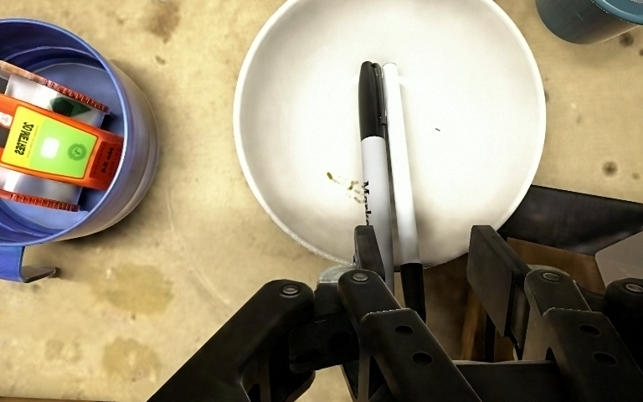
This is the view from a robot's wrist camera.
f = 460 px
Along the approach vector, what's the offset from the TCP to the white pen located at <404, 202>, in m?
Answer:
It's 0.05 m.
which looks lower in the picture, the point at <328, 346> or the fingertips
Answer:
The point at <328, 346> is lower in the picture.
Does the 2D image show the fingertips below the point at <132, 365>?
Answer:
No.
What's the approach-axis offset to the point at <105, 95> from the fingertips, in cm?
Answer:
11 cm in the pointing direction.
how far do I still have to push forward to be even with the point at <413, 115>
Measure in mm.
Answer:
104 mm from the fingertips.
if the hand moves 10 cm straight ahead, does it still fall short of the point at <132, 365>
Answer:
No
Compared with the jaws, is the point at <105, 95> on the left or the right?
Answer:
The point at <105, 95>? left.
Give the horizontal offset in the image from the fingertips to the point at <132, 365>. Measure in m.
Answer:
Just about 0.14 m to the left.
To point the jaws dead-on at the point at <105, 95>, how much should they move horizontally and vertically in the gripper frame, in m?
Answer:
Move 0.16 m to the left and 0.04 m up.
